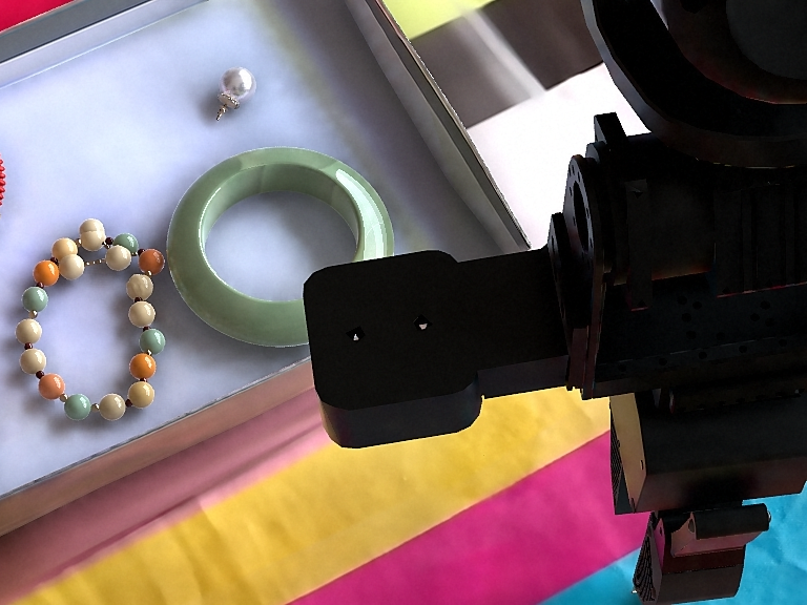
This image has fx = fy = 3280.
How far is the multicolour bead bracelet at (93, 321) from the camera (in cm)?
123.3
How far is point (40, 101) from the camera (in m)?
1.258
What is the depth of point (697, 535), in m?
1.001
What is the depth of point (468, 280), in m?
0.960
